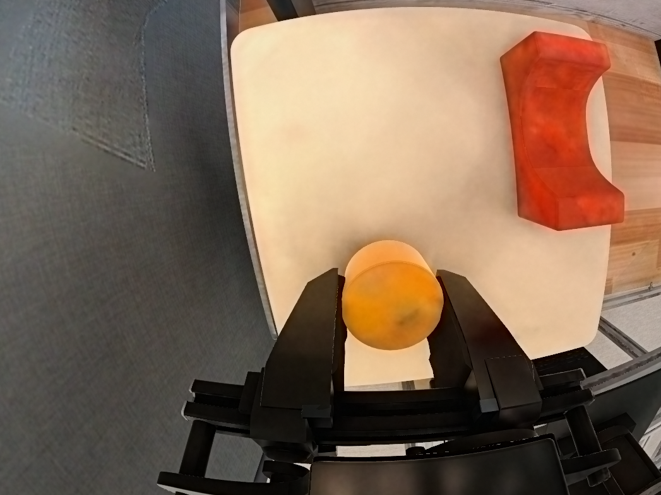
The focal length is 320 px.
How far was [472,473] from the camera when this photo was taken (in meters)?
0.024

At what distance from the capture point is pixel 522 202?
9.5 centimetres

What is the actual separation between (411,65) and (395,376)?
12.2cm

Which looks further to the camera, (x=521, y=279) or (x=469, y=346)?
(x=521, y=279)

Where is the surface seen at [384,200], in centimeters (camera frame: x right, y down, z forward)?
(1.9, -1.6, 10.8)

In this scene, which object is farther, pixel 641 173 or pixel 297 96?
pixel 641 173

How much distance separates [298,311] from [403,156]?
2.48 inches

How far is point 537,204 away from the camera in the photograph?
85mm

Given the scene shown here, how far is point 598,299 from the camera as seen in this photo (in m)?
0.106

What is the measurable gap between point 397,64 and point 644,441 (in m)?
0.516

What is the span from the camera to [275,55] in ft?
0.324

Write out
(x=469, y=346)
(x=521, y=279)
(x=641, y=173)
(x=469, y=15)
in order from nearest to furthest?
(x=469, y=346) → (x=469, y=15) → (x=521, y=279) → (x=641, y=173)

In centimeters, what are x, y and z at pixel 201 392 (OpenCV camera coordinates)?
(-3.1, 3.4, 6.5)

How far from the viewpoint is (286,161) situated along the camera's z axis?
0.108 metres

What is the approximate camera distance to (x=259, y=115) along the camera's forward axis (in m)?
0.105

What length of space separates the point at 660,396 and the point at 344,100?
15.10 inches

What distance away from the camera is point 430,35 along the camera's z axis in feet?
0.299
